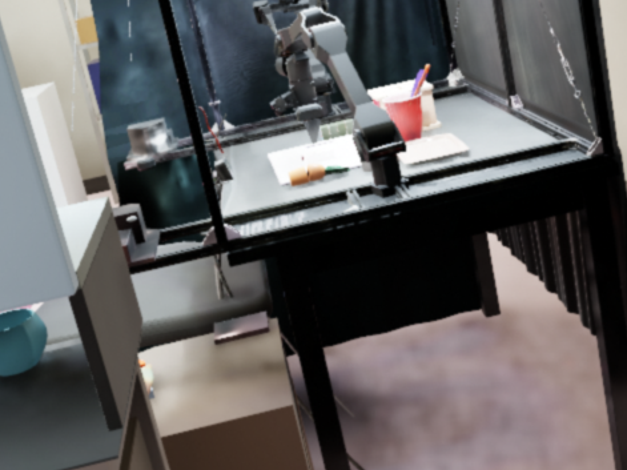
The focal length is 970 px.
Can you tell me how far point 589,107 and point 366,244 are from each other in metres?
0.523

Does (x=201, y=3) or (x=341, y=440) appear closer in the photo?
(x=341, y=440)

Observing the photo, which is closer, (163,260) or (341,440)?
(163,260)

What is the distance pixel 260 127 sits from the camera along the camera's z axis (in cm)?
296.7

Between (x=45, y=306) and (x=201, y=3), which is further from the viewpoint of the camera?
(x=201, y=3)

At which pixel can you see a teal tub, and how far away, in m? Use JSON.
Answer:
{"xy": [19, 345], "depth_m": 1.434}

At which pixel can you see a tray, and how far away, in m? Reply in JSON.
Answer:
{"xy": [445, 143], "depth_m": 2.265}

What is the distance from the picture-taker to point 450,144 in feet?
7.353

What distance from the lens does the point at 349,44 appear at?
2.958m

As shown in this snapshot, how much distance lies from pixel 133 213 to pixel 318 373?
0.476 metres

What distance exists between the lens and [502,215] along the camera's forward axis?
188.6 centimetres

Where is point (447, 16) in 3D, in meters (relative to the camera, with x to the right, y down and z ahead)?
(0.407, -0.661, 2.923)

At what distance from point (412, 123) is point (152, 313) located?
760 mm

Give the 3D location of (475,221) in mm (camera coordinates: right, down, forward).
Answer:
(315, -26, 1885)

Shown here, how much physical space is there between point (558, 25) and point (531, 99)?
328 mm

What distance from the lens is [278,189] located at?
2.191 metres

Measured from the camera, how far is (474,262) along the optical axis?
3.130 m

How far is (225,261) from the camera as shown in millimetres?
2486

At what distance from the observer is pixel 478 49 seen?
268.1cm
